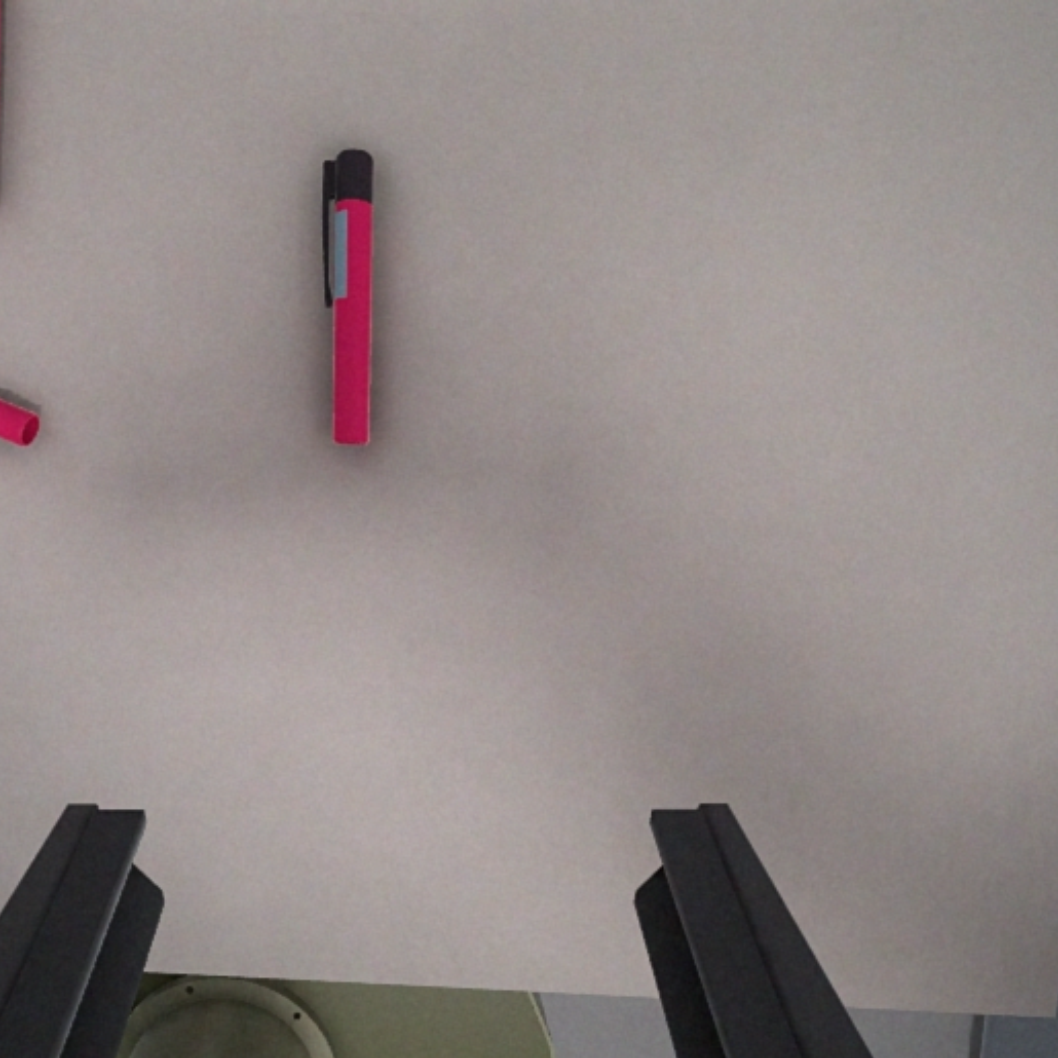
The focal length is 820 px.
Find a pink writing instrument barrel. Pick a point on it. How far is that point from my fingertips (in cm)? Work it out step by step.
Where the fingertips would meet: pixel (400, 792), depth: about 14.7 cm
Pink writing instrument barrel: pixel (348, 379), depth: about 23.9 cm
Ahead = object depth - fingertip depth = 23.9 - 14.7 = 9.2 cm
Right of the fingertips: about -1.7 cm
Down from the fingertips: about -9.7 cm
Total distance = sqrt(ahead^2 + right^2 + down^2) = sqrt(9.2^2 + (-1.7)^2 + (-9.7)^2) = 13.5 cm
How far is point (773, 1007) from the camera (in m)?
0.100
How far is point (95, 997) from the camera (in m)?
0.116
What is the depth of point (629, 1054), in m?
1.060
